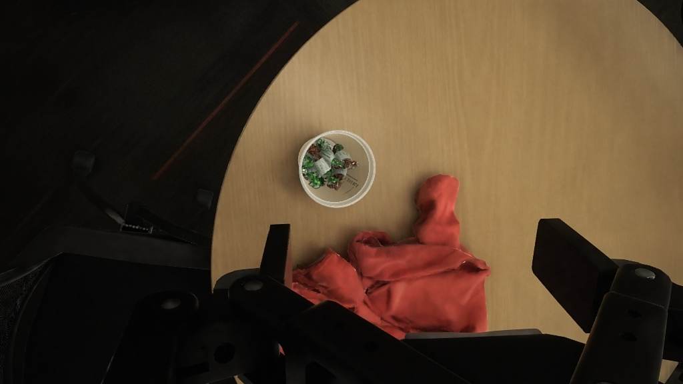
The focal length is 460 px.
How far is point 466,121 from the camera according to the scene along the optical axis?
0.697m

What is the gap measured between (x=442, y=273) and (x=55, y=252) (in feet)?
1.836

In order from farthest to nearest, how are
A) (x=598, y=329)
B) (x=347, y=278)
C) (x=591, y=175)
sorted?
(x=591, y=175) > (x=347, y=278) > (x=598, y=329)

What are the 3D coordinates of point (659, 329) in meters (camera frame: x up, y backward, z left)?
(-0.027, -0.090, -0.062)

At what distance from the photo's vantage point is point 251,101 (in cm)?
132.4

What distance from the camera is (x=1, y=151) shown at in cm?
119.4

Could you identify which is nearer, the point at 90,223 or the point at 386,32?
the point at 386,32

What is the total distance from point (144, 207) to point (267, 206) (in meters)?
0.408

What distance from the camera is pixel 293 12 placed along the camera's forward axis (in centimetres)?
130.8

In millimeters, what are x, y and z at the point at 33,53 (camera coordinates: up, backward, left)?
(352, -1173, 781)

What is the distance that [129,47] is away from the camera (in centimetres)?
122.3

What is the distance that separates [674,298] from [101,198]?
3.511 ft

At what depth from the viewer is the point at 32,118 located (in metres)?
1.198

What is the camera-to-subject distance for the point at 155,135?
1.277 metres

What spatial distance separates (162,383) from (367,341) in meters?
0.037

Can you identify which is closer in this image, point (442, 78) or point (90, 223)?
point (442, 78)

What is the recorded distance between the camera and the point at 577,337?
31.97 inches
